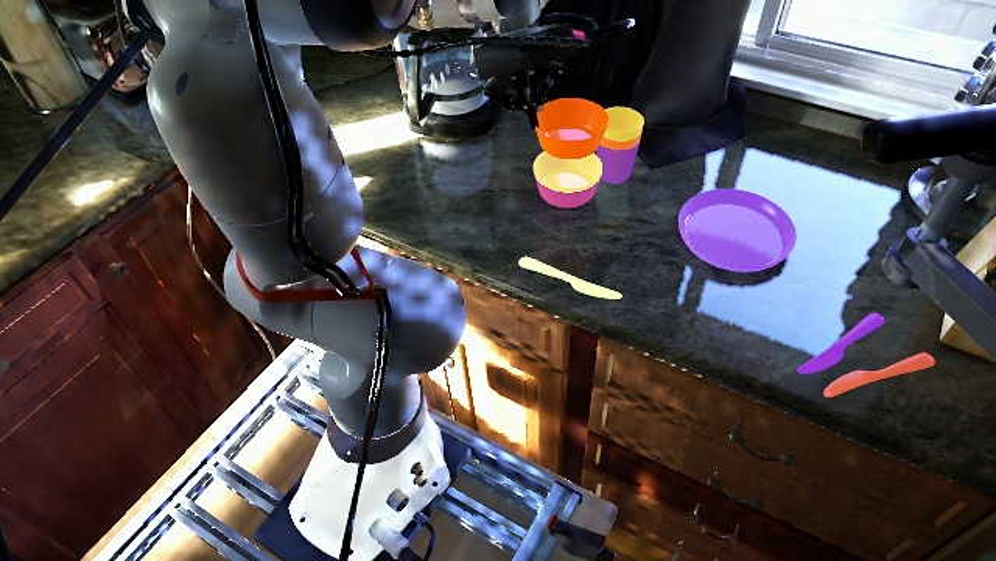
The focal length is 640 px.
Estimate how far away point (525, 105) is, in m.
0.984
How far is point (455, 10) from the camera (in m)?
0.755
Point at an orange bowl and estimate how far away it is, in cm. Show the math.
Pixel: (573, 131)
Edges: (535, 128), (606, 128)
Apparent size = 606 - 535 = 71 px
Real size: about 11.5 cm
Depth = focal length * real size / apparent size = 640 * 11.5 / 71 = 103.7 cm
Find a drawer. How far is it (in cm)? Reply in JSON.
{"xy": [643, 424], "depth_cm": 113.5}
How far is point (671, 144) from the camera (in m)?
1.233
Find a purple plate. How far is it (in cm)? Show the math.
Pixel: (744, 245)
Edges: (678, 215), (795, 245)
Apparent size = sqrt((795 - 678)^2 + (245 - 215)^2) = 121 px
Real size: about 18.7 cm
Depth = focal length * real size / apparent size = 640 * 18.7 / 121 = 98.9 cm
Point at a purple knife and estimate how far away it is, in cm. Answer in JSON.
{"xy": [856, 331], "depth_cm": 92.7}
